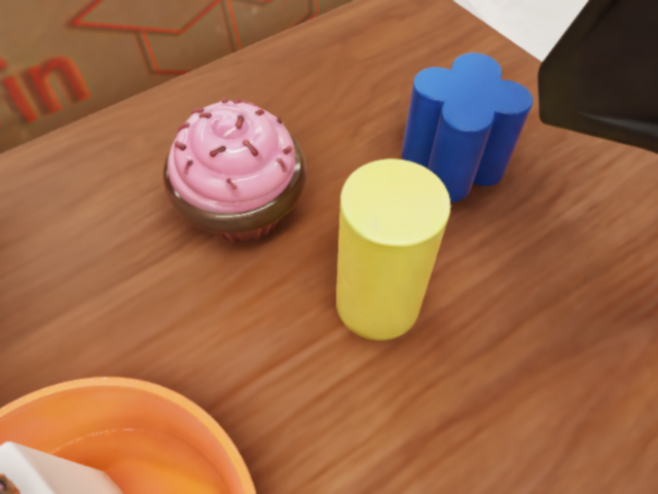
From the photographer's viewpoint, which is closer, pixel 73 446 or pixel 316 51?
pixel 73 446

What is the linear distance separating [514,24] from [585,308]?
5.009 feet

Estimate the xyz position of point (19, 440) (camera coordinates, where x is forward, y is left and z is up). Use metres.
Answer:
(0.158, 0.087, -0.054)

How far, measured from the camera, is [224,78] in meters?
0.268

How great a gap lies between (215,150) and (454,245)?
0.319 feet

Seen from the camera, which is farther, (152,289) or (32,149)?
(32,149)

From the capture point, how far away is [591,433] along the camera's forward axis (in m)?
0.176

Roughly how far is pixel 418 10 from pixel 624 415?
22.0 cm

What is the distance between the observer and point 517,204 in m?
0.227

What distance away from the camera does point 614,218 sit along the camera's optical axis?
0.733ft

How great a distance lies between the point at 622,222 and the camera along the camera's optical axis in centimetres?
22.2

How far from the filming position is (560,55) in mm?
108

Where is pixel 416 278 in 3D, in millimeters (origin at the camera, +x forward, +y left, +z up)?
(162, -25, -9)

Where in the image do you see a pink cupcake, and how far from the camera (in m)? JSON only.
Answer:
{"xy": [230, 152], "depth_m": 0.178}

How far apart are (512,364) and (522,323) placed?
1.7 cm

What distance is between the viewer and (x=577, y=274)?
209 millimetres

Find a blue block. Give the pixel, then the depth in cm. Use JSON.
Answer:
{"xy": [466, 143], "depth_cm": 19.9}

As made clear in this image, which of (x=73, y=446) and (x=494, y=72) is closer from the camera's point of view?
(x=73, y=446)

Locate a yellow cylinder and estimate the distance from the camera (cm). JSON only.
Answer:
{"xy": [401, 221], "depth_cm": 14.8}

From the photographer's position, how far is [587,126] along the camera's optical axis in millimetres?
107
